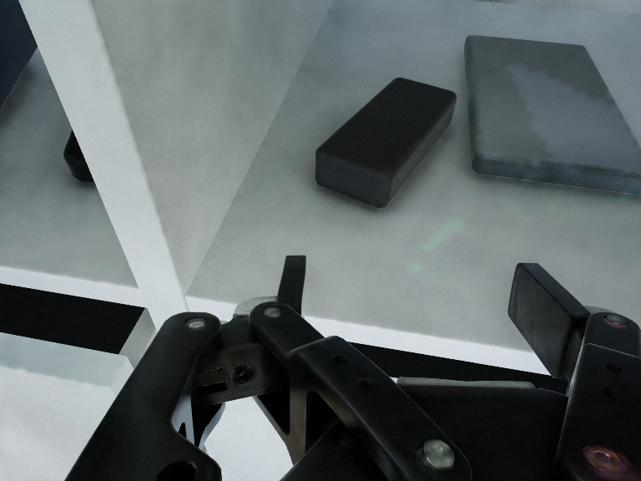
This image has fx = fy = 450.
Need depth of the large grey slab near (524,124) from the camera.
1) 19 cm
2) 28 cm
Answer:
2
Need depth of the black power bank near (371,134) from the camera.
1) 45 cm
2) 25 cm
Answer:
2
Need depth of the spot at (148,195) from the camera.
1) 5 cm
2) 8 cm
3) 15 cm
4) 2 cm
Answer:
3
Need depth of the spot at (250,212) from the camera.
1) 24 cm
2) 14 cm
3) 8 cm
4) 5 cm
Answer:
1
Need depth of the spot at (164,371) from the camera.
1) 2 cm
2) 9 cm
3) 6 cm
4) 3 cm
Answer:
2
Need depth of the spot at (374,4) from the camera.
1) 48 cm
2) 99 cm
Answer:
1
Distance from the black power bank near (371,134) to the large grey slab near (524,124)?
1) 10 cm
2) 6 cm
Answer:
1
